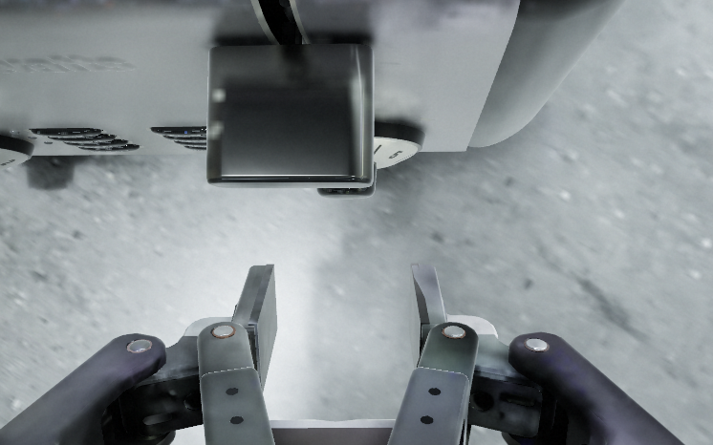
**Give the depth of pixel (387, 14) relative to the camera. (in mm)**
119 millimetres

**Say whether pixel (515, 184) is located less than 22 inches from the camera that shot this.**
yes

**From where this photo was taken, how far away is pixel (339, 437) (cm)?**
13.2 centimetres

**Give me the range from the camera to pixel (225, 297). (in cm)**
28.1 centimetres

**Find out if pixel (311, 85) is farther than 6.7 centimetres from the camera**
yes

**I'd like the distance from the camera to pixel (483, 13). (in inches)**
4.6 inches

